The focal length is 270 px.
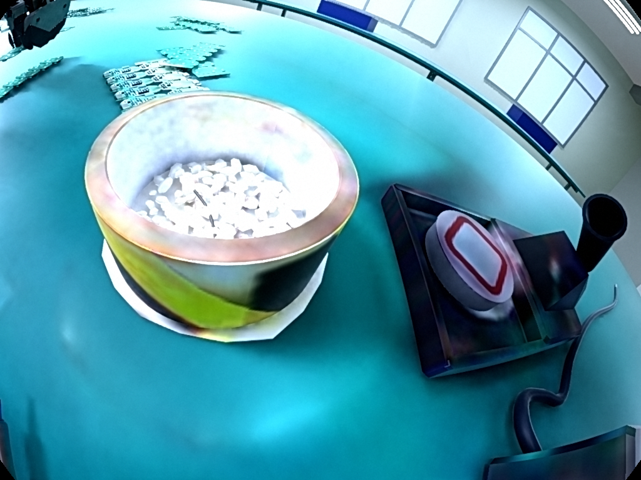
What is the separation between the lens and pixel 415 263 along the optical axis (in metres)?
0.12

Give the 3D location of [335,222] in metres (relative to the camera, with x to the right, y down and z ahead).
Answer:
(0.004, -0.005, 0.069)

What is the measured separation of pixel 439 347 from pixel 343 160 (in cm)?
7.8

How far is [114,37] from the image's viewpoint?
0.747 ft

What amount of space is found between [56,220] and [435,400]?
6.96 inches

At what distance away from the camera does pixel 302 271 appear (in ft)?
0.23

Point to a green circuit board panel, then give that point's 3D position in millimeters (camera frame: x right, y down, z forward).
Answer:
(183, 60), at (-132, -174, 194)

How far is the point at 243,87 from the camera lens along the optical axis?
0.20 m

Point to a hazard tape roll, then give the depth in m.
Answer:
[256, 147], 0.117 m

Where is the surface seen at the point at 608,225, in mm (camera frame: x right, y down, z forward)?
(196, -10, 106)

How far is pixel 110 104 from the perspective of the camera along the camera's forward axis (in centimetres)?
13.1

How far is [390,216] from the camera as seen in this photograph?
141 mm

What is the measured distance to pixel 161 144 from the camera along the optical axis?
0.302ft

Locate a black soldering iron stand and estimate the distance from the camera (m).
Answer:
(549, 303), 0.125 m

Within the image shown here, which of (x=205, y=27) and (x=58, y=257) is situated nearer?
(x=58, y=257)

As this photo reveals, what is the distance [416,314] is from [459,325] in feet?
0.09

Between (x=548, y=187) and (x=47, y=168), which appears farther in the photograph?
(x=548, y=187)

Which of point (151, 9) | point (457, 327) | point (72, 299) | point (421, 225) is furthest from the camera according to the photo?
point (151, 9)

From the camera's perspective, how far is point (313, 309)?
98 millimetres

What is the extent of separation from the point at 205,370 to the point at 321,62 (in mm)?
422
